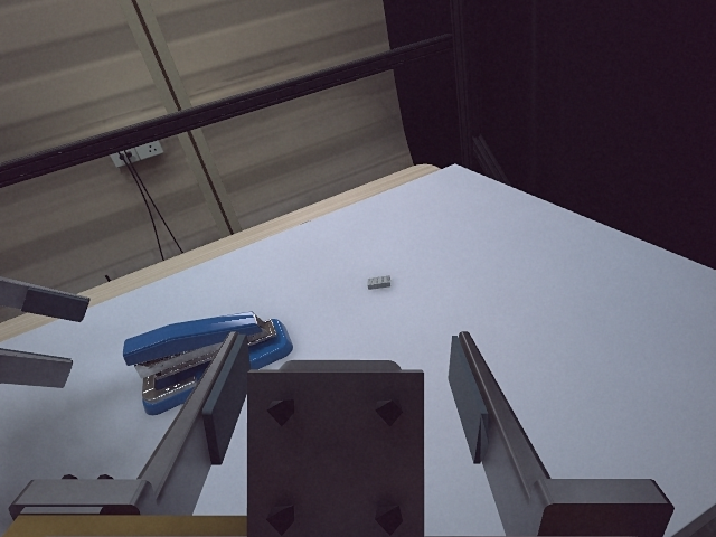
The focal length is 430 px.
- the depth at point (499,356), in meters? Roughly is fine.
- 0.34m
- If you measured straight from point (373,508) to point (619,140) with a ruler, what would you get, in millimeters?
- 1492mm
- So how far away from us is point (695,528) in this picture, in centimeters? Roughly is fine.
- 23cm
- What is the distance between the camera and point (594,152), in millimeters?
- 1363mm
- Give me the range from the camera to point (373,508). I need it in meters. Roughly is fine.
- 0.07m
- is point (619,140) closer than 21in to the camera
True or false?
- false
